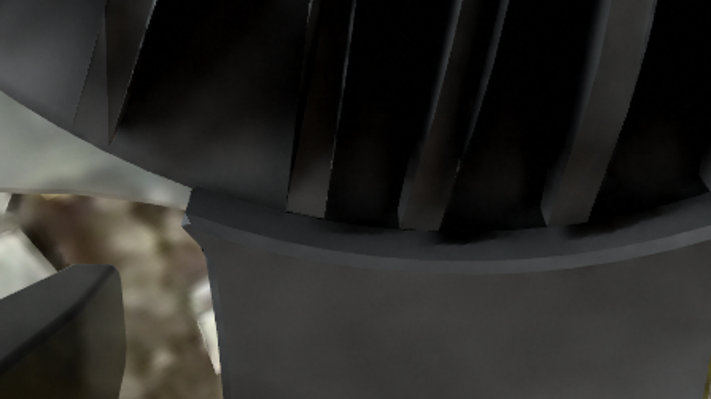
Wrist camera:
Between the surface at (112, 167) and the surface at (681, 61), the one more in the foreground is the surface at (681, 61).
The surface at (423, 247) and the surface at (112, 167) are 0.040 m apart.
The direct distance between the surface at (86, 310) and the surface at (681, 61) works out to 0.053 m.
The scene depth at the surface at (602, 18) is 0.080 m.
From the lens, the surface at (423, 247) is about 0.094 m away.
From the lens, the surface at (86, 310) is about 0.095 m away.
Along the camera's viewing axis, the surface at (689, 83) is 0.091 m out.
The segment joining the surface at (602, 18) and the surface at (689, 83) has a length of 0.015 m.
